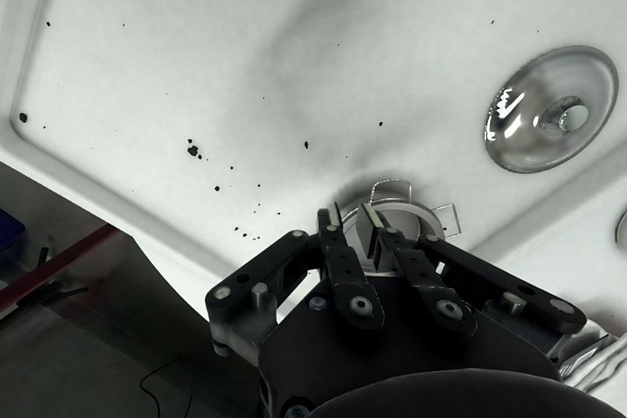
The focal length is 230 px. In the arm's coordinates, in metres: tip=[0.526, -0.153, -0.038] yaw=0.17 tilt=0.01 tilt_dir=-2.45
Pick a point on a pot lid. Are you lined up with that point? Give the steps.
Pot lid: pixel (575, 89)
Where the gripper would land: (336, 186)
Gap right in the image ≈ 0.167 m
Gap up in the image ≈ 0.086 m
Image right, in the arm's axes = (cos(yaw), sin(yaw)) = (cos(0.17), sin(0.17)) = (0.986, 0.169)
Image up, in the arm's axes = (-sin(yaw), cos(yaw)) = (-0.169, 0.986)
Move = gap right * image right + gap up * image up = 0.167 * (0.986, 0.169) + 0.086 * (-0.169, 0.986) = (0.150, 0.113) m
Target = tip + move = (0.526, -0.153) + (0.150, 0.113) = (0.676, -0.040) m
Length of the move = sqrt(0.150^2 + 0.113^2) = 0.188 m
Lined up (within 0.02 m)? 0.188 >= 0.02, so no
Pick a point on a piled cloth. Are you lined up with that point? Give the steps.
Piled cloth: pixel (598, 361)
Where the gripper would land: (336, 186)
Gap right in the image ≈ 0.292 m
Gap up in the image ≈ -0.174 m
Image right, in the arm's axes = (cos(yaw), sin(yaw)) = (cos(0.17), sin(0.17)) = (0.986, 0.169)
Image up, in the arm's axes = (-sin(yaw), cos(yaw)) = (-0.169, 0.986)
Move = gap right * image right + gap up * image up = 0.292 * (0.986, 0.169) + (-0.174) * (-0.169, 0.986) = (0.317, -0.122) m
Target = tip + move = (0.526, -0.153) + (0.317, -0.122) = (0.843, -0.275) m
Length of the move = sqrt(0.317^2 + (-0.122)^2) = 0.340 m
Lined up (within 0.02 m)? 0.340 >= 0.02, so no
